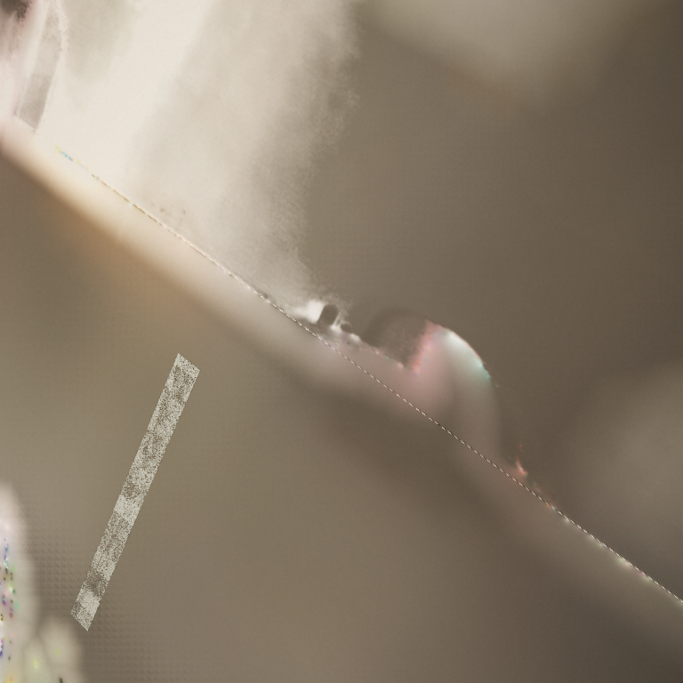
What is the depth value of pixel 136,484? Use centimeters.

about 68.4 cm

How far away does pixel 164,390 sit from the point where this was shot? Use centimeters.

about 65.3 cm

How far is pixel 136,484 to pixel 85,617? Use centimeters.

about 16.1 cm

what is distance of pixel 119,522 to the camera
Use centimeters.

about 70.1 cm

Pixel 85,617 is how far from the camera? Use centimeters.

about 74.2 cm

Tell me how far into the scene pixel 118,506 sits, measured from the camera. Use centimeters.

about 69.9 cm

